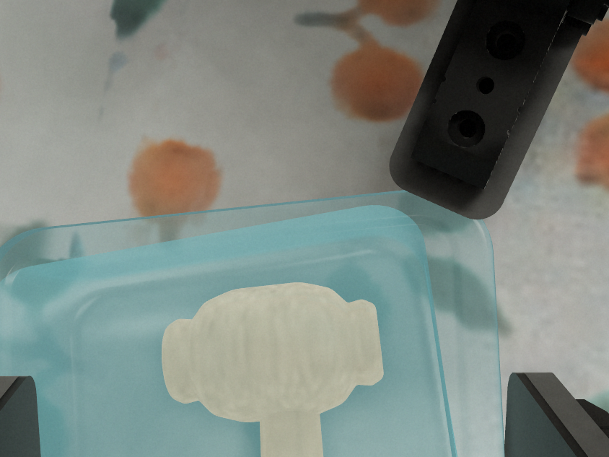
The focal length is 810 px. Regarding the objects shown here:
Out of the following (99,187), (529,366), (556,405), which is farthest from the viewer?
(99,187)

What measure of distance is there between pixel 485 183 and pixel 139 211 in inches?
4.39

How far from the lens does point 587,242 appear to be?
206 millimetres

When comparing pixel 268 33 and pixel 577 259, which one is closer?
pixel 577 259

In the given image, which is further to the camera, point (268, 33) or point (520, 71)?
point (268, 33)

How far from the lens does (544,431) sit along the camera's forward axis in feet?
0.42

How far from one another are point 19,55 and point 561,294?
0.17 metres

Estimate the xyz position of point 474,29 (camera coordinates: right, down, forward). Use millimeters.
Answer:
(29, -34, 137)

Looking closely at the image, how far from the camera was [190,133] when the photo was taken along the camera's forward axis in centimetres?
22.5

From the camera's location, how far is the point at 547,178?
0.21 m

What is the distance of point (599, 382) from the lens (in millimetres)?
199

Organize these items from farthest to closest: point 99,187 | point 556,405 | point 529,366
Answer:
point 99,187 → point 529,366 → point 556,405

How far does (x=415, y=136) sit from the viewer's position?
0.488 ft

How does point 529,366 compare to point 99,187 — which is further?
point 99,187

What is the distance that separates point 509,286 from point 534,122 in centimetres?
7.3

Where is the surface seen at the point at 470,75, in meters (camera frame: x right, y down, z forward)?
(0.028, -0.026, 0.138)

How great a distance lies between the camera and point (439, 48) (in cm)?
14.5

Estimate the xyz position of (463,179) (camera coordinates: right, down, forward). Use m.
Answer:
(0.028, -0.009, 0.143)

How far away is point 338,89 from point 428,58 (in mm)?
26

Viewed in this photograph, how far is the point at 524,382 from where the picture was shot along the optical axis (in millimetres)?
139

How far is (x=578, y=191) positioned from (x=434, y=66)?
82 millimetres

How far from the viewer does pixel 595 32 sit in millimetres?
219
